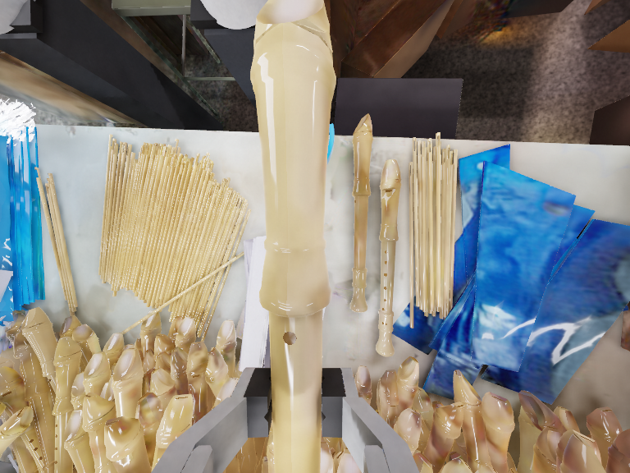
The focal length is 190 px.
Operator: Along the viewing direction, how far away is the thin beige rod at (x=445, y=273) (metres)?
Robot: 0.316 metres
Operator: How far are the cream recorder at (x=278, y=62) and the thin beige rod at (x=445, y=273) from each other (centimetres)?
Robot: 36.1 centimetres
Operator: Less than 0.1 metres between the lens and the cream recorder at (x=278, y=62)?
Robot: Yes
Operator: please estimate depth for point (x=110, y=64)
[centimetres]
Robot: 50.3 centimetres
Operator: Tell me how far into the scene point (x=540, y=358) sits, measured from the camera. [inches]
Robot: 12.2 inches
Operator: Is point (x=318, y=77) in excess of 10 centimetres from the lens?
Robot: No
